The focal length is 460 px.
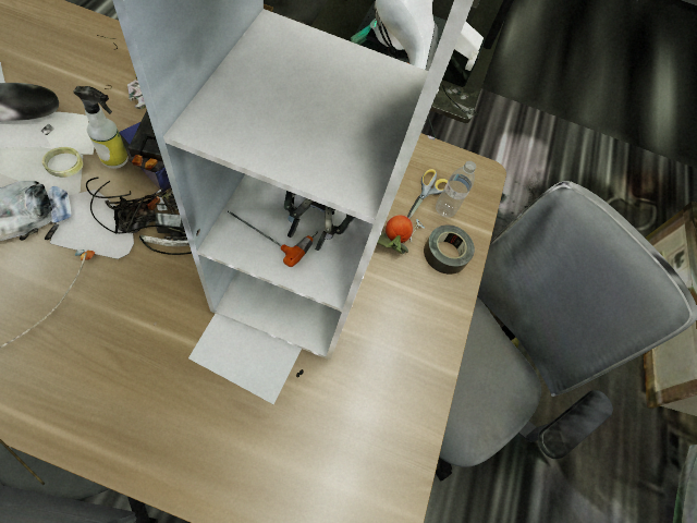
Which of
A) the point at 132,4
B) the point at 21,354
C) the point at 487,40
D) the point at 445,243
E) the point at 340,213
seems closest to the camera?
the point at 132,4

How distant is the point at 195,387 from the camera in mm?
1037

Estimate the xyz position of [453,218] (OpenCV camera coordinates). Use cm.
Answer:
(30.7, -12.6, 135.9)

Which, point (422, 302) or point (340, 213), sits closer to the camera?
point (340, 213)

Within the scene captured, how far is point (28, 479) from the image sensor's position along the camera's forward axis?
1103 mm

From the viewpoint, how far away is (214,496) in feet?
3.10

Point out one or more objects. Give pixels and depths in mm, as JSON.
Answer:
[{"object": "tape roll", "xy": [455, 264], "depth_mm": 1228}, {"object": "white sheet", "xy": [20, 161], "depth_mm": 1236}]

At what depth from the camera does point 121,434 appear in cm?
97.2

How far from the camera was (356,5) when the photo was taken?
1.63 metres

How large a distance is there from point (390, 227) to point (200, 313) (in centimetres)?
52.9

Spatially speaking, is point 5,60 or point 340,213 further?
point 5,60

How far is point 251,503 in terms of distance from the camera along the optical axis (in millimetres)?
947

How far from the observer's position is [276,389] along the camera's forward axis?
1.06 m

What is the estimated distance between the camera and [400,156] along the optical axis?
1.536ft

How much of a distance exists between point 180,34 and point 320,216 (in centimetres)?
44.4

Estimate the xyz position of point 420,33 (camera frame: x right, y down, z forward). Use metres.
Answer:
(0.138, -0.435, 0.886)

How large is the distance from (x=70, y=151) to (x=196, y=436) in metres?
0.84

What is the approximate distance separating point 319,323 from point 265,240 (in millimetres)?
330
